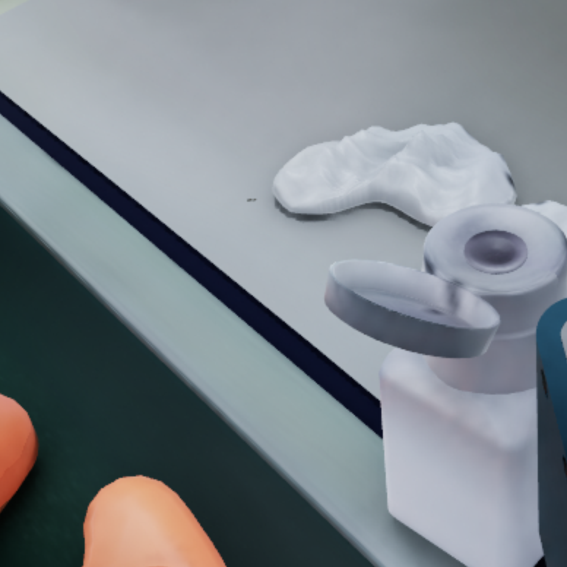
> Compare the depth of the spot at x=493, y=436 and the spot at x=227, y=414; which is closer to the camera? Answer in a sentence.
From the camera's viewpoint, the closer of the spot at x=493, y=436 and the spot at x=227, y=414 is the spot at x=493, y=436.
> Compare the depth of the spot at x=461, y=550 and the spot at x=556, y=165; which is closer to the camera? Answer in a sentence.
From the camera's viewpoint, the closer of the spot at x=461, y=550 and the spot at x=556, y=165 is the spot at x=461, y=550.
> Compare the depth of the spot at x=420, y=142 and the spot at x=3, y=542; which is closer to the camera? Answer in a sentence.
From the camera's viewpoint, the closer of the spot at x=420, y=142 and the spot at x=3, y=542 is the spot at x=3, y=542.
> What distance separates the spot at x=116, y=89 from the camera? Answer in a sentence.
The distance from the camera to the spot at x=116, y=89 is 649 millimetres.
